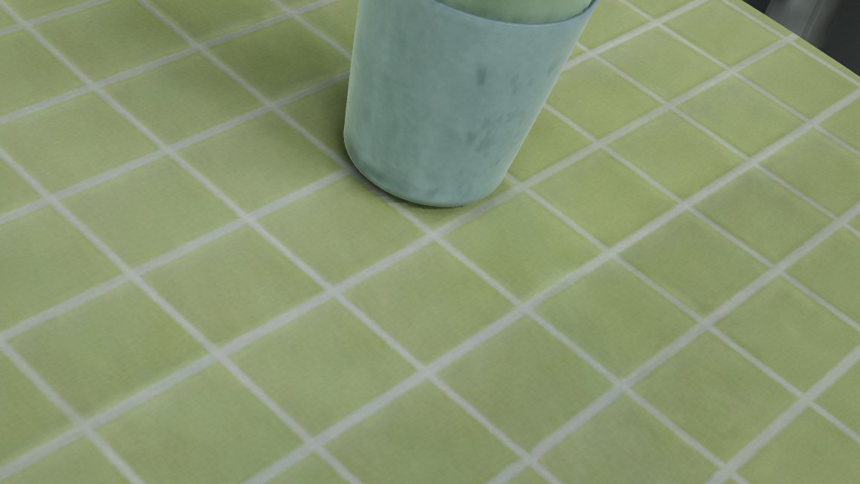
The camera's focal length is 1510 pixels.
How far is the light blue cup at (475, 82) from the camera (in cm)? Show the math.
True size ~ 6.4 cm
Opposite edges: (353, 43), (544, 104)
Apparent size = sqrt((544 - 353)**2 + (104 - 43)**2) = 201 px
Distance = focal length * true size / apparent size = 1510 * 6.4 / 201 = 48.1 cm
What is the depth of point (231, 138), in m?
0.509
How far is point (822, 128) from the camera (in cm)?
60.1
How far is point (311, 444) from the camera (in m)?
0.411
